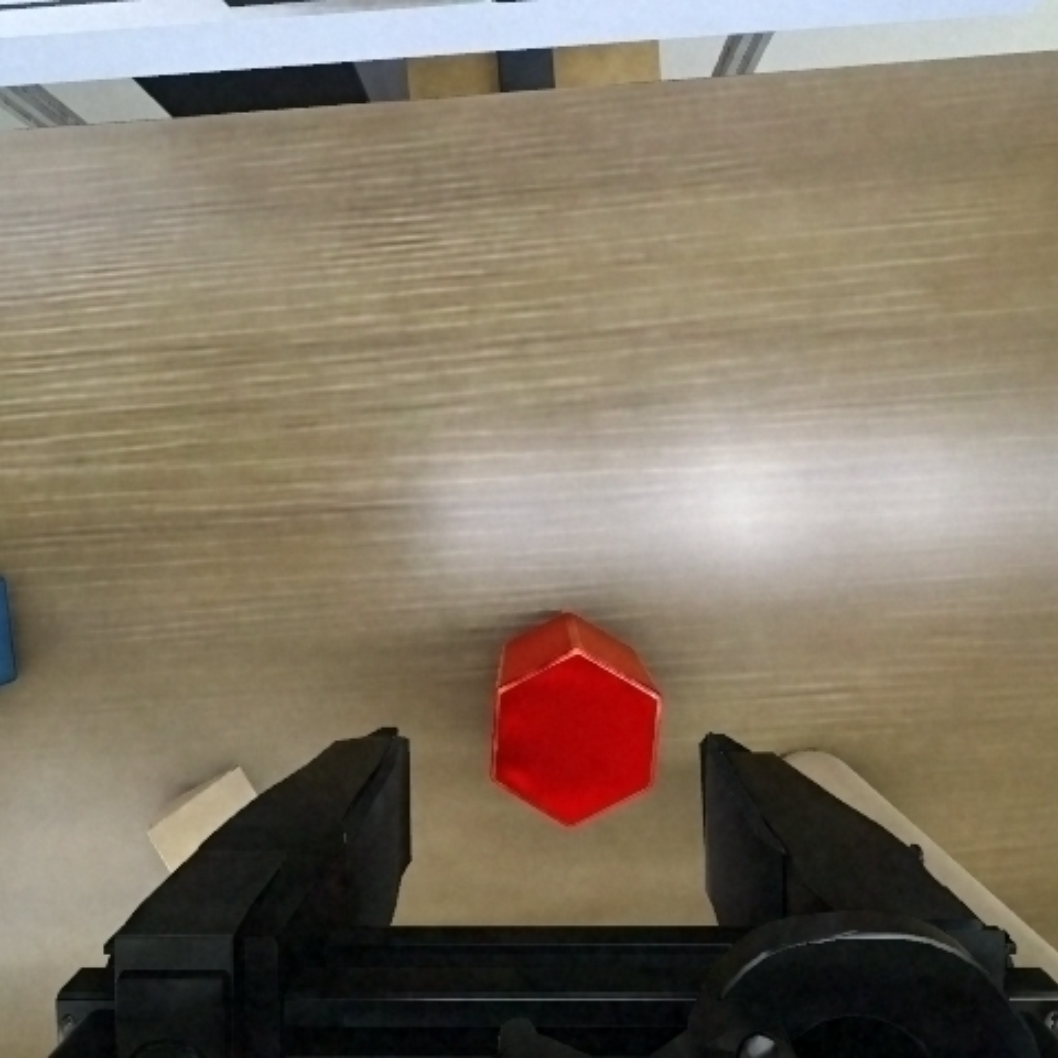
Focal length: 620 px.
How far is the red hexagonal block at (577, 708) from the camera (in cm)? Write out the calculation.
Actual size ≈ 5.0 cm
Opposite edges: (565, 826), (586, 621)
Size in the image = √((586 − 565)² + (826 − 621)²) = 206 px
Depth = focal length × actual size / size in the image = 620 × 5.0 / 206 = 15.0 cm
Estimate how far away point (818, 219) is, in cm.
17.0
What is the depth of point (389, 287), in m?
0.17
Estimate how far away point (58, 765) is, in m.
0.18
